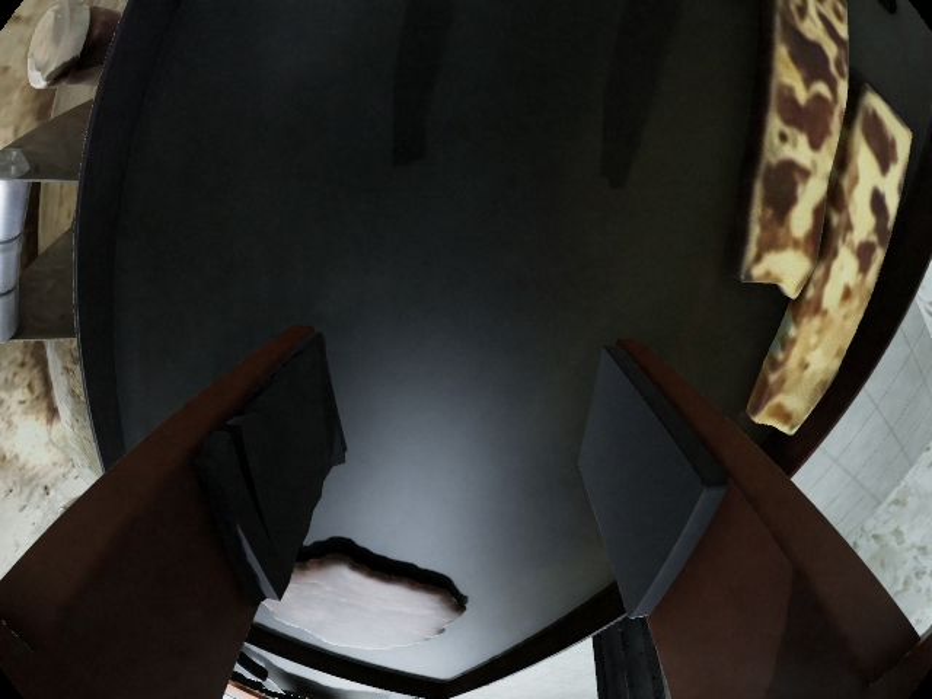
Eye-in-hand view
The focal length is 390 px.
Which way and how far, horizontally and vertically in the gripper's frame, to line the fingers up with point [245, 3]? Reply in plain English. Aligning the claw with point [245, 3] in the gripper's frame takes 0.065 m left and 0.103 m up.
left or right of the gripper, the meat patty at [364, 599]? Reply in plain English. Aligning the TCP with the meat patty requires a shift to the left.
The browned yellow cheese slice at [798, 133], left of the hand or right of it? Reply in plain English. With respect to the fingers, the browned yellow cheese slice at [798, 133] is located on the right.
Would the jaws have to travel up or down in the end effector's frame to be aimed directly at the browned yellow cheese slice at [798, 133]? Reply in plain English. In the tool frame, the vertical direction toward the browned yellow cheese slice at [798, 133] is up.
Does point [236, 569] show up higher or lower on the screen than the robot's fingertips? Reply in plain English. In the picture, point [236, 569] appears lower than the robot's fingertips.
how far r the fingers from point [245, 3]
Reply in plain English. The distance separating point [245, 3] from the fingertips is 0.129 m.
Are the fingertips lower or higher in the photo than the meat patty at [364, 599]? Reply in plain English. In the photo, the fingertips appear higher than the meat patty at [364, 599].
